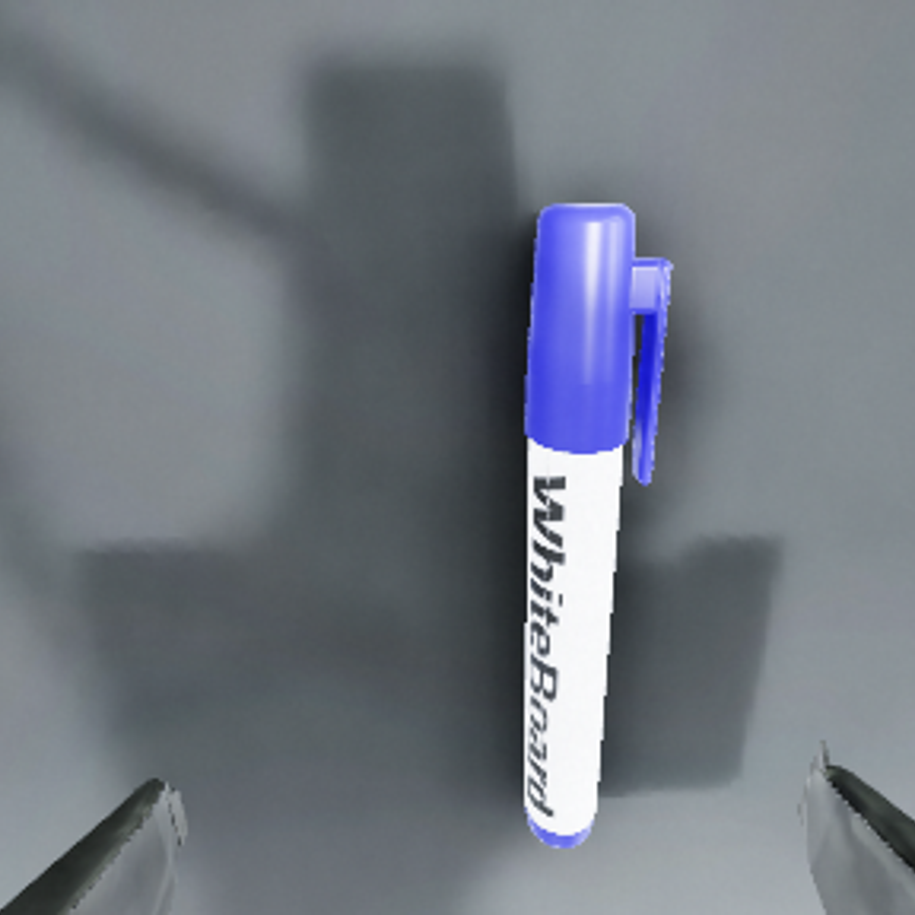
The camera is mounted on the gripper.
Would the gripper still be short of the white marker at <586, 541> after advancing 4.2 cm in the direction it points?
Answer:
no
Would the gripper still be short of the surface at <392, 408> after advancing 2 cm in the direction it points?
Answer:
yes
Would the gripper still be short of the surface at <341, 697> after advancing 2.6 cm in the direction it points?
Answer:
yes
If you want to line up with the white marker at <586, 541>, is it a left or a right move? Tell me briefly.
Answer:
Easy: right.
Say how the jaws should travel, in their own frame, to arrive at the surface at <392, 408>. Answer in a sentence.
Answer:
The hand-frame displacement from the fingertips to the surface at <392, 408> is 1.8 cm to the left, 4.4 cm up and 4.8 cm forward.
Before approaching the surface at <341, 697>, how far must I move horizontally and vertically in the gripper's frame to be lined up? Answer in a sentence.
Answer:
The alignment correction needed for the surface at <341, 697> in gripper coordinates is 3.3 cm to the left and 2.5 cm down.
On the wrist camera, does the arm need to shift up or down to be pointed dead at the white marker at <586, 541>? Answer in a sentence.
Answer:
Head up to aim at the white marker at <586, 541>.
